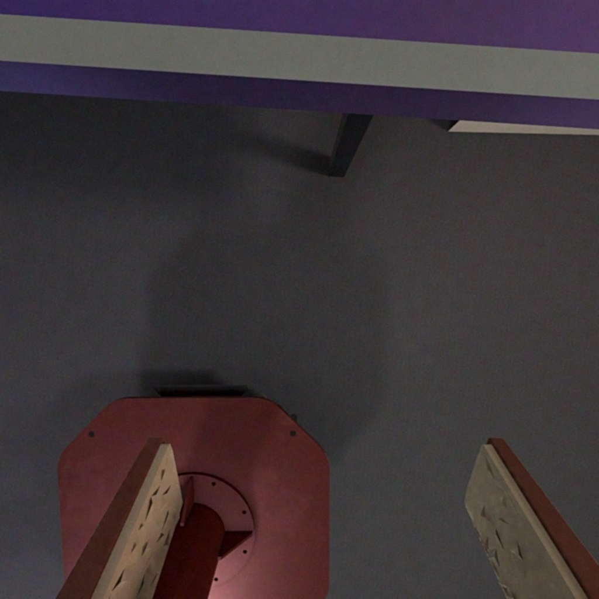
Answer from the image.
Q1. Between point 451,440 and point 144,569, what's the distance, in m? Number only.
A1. 1.057

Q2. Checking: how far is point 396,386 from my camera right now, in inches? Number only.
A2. 37.5

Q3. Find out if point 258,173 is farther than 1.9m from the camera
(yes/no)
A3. No.

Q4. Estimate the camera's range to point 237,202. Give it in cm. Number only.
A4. 91.1

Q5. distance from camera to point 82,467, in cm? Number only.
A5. 71.8

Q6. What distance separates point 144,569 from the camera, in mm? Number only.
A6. 70

